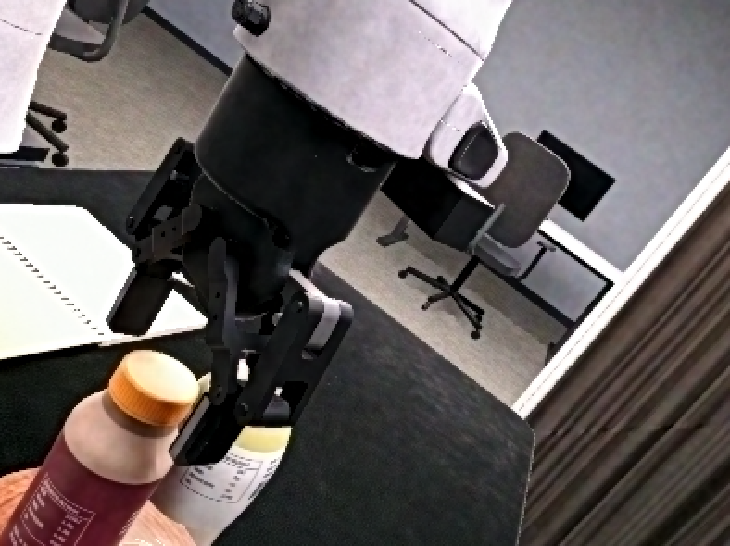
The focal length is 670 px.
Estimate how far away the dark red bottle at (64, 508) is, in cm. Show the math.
Physical span ≈ 5.4 cm
Edges: (28, 487), (122, 542)
Span in pixels = sqrt((122 - 28)^2 + (542 - 487)^2) = 109 px
Distance = focal length * physical span / span in pixels = 670 * 5.4 / 109 = 33.2 cm
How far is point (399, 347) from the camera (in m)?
1.041
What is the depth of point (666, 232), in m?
1.250
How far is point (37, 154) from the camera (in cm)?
83.2
